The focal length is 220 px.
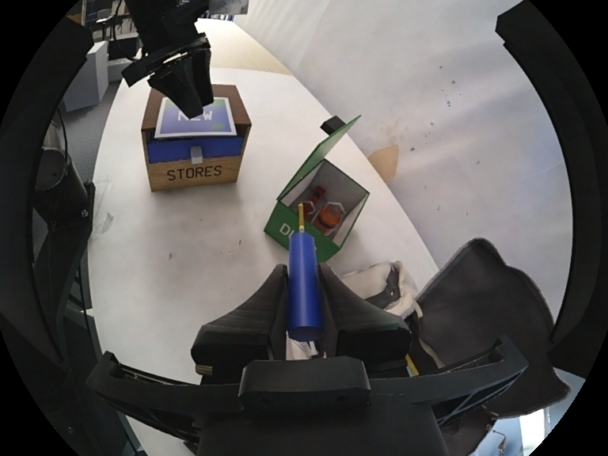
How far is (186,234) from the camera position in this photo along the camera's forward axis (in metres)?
0.324

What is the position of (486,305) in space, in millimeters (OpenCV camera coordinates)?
(281, 120, 243)

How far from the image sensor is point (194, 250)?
0.317 metres

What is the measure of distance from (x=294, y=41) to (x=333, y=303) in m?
1.295

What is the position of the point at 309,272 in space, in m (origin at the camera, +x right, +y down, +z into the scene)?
(0.003, 0.025, 0.120)

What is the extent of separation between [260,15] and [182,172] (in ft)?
5.438

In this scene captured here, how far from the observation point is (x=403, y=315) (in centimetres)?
27.0

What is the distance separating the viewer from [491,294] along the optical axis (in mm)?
238

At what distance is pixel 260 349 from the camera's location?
0.163 feet

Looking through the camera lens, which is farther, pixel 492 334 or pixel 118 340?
pixel 492 334

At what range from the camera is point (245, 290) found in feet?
1.049

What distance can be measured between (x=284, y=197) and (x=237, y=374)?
291mm

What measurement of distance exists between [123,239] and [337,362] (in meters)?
0.381

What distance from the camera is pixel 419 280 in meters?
0.482

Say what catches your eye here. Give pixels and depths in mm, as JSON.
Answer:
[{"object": "orange cylinder", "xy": [323, 221], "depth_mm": 393}, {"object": "dark red stick", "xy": [319, 190], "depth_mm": 463}]

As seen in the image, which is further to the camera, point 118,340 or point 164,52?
point 118,340

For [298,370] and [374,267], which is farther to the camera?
[374,267]

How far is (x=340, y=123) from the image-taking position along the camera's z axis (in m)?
0.288
